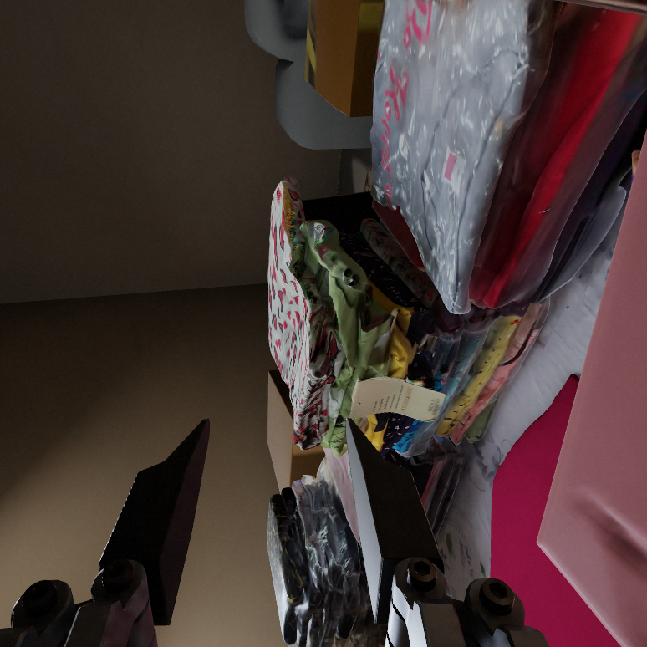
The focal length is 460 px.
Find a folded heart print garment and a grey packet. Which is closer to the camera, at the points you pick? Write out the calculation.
Folded heart print garment: pixel (286, 248), depth: about 60.9 cm
Grey packet: pixel (496, 60), depth: about 30.2 cm
Compare the depths: 30.2 < 60.9
Closer to the camera: grey packet
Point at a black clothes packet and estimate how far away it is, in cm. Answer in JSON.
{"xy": [310, 602], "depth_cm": 85.6}
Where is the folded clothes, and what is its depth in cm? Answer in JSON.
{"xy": [343, 303], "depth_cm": 47.0}
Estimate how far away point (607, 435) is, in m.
0.215
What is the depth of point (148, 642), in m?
0.092
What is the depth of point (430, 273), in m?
0.440
